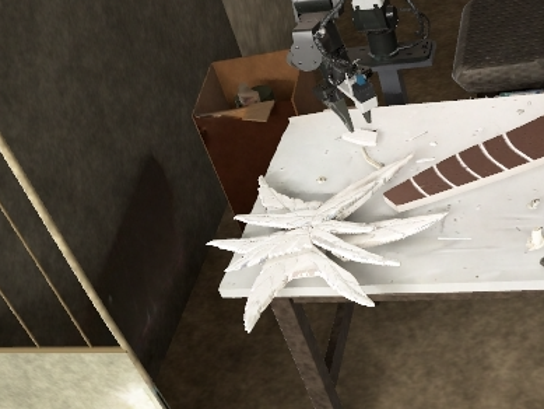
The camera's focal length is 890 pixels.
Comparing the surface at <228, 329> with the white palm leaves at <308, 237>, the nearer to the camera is the white palm leaves at <308, 237>.
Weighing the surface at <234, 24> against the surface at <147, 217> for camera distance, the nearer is the surface at <147, 217>.
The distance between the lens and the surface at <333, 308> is 2.2 meters.
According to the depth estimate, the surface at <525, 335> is 1.9 meters from the camera.
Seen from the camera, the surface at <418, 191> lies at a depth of 1.5 meters.
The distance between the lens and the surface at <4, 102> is 1.7 meters.
